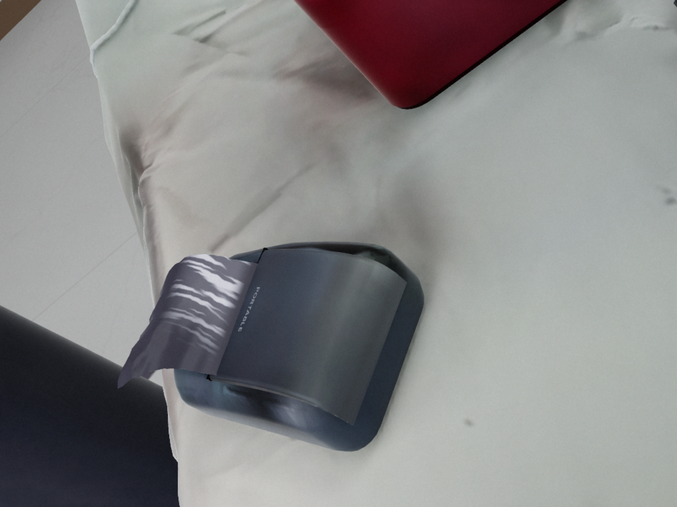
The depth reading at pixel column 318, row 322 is 14 inches.
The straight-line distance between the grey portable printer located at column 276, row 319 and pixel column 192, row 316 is 2 inches.
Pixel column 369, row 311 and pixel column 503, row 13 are 7 inches apart.
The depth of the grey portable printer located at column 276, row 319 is 15 inches.
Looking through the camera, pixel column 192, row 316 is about 16 inches away.
